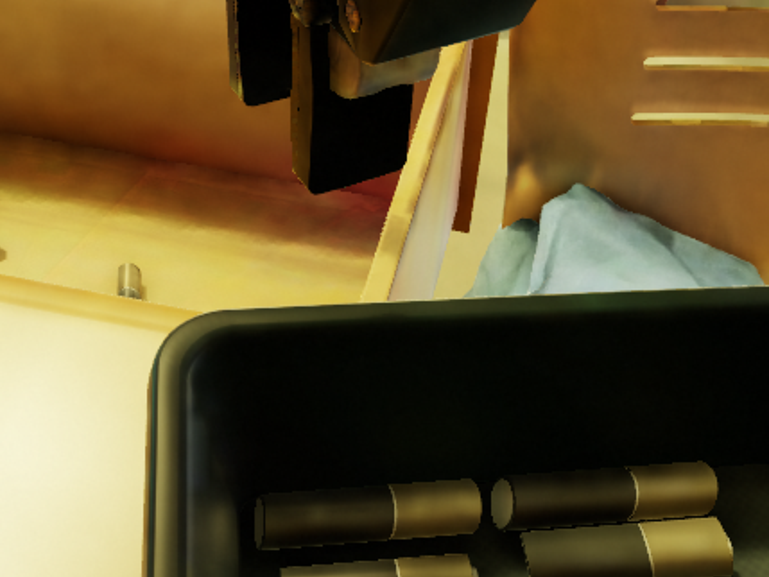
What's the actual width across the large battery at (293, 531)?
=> 12 mm
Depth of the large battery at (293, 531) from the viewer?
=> 271 mm
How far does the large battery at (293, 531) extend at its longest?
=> 51 mm
